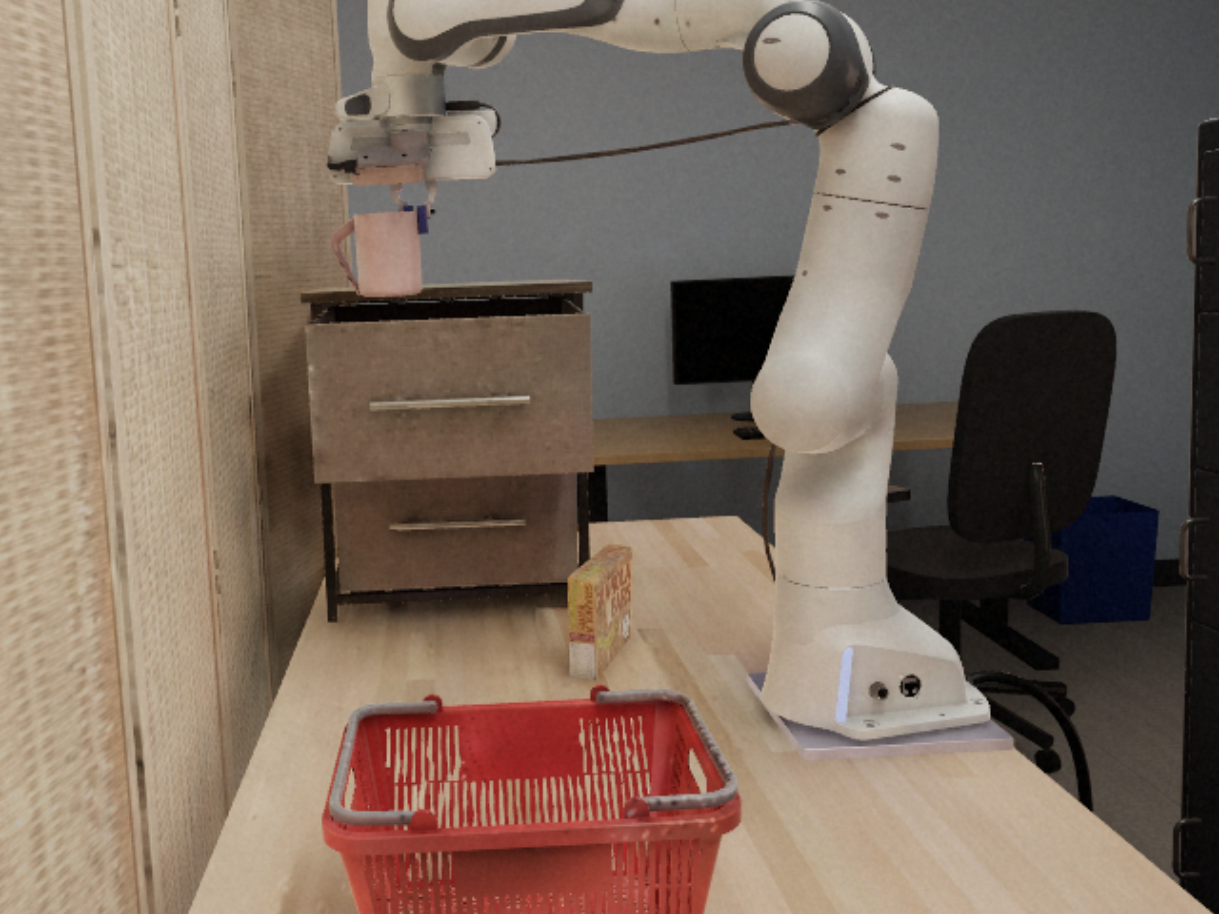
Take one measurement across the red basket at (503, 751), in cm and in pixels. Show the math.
Actual size ~ 25.7 cm
Edge pixels: (335, 849), (736, 827)
Size in the image = sqrt((736 - 335)**2 + (849 - 827)**2) = 402 px
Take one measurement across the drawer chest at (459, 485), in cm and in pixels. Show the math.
Actual size ~ 45.1 cm
Edge pixels: (445, 284), (468, 597)
Size in the image = sqrt((468 - 445)**2 + (597 - 284)**2) = 314 px
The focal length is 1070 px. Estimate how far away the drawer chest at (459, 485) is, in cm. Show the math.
Depth = focal length * actual size / size in the image = 1070 * 45.1 / 314 = 153.7 cm
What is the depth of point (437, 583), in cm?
153.0
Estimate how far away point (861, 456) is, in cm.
109.9
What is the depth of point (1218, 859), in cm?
108.1
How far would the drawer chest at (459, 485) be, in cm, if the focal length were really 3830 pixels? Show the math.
Depth = focal length * actual size / size in the image = 3830 * 45.1 / 314 = 550.1 cm
